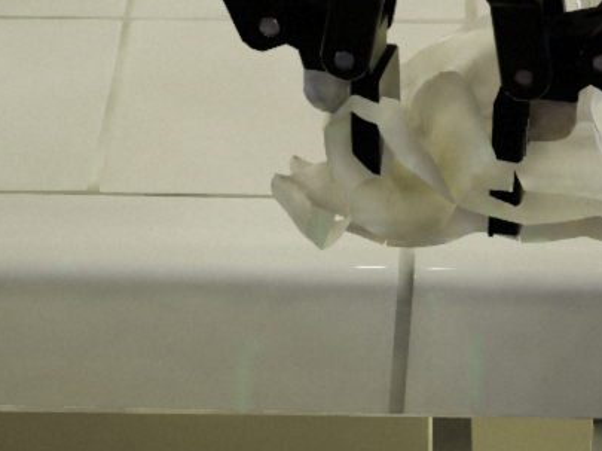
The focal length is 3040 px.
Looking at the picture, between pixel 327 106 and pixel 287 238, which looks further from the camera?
pixel 287 238

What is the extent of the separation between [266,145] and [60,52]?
0.089 meters

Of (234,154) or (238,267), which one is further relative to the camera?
(234,154)

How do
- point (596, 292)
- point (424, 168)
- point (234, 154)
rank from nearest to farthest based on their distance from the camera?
point (424, 168) < point (596, 292) < point (234, 154)

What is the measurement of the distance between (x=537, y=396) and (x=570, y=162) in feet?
0.544

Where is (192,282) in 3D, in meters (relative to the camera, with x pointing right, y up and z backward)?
(-0.030, -0.016, -0.845)

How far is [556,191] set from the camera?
708 mm

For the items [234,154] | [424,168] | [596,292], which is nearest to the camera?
[424,168]

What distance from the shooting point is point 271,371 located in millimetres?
864

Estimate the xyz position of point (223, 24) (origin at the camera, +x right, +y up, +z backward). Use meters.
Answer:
(-0.025, 0.064, -0.973)

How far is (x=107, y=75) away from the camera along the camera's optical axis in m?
0.945

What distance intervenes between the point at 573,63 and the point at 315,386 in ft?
0.651

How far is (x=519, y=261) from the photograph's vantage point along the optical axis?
84.4 cm

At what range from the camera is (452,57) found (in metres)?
0.749

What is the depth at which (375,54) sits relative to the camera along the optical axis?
71.3 centimetres

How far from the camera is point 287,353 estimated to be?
85.9cm

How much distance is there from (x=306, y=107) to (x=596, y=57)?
24.7cm

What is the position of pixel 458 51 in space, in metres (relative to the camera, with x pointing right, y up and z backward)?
(0.039, 0.043, -0.750)

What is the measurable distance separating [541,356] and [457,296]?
1.26 inches

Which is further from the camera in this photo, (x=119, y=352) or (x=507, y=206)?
(x=119, y=352)

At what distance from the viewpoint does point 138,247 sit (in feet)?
2.794

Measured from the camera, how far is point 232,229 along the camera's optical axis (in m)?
0.863

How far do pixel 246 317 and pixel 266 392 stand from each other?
28 mm
